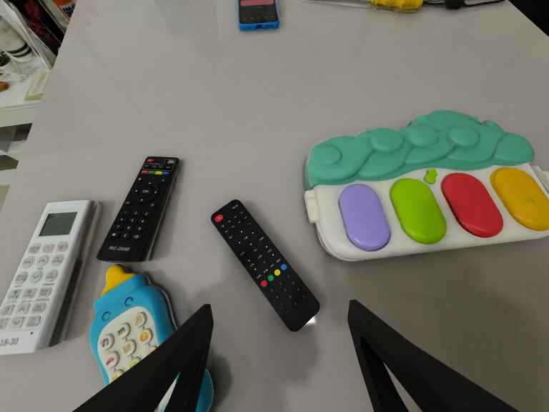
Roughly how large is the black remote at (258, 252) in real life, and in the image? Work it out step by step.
Actual size ≈ 15.1 cm
Edges: (224, 205), (308, 321)
Size in pixels = sqrt((308 - 224)^2 + (321 - 205)^2) = 143 px
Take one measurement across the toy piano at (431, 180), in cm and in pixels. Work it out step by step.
Actual size ≈ 29.1 cm
Edges: (304, 196), (538, 167)
Size in pixels = sqrt((538 - 304)^2 + (196 - 167)^2) = 236 px
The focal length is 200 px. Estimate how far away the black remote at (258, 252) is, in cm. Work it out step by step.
Depth = focal length * actual size / size in pixels = 200 * 15.1 / 143 = 21.1 cm
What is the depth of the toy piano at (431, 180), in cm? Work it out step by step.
Depth = focal length * actual size / size in pixels = 200 * 29.1 / 236 = 24.7 cm
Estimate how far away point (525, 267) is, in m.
0.226
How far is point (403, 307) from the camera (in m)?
0.213
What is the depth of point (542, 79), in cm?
33.6
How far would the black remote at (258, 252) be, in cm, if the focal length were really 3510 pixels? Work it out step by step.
Depth = focal length * actual size / size in pixels = 3510 * 15.1 / 143 = 370.6 cm
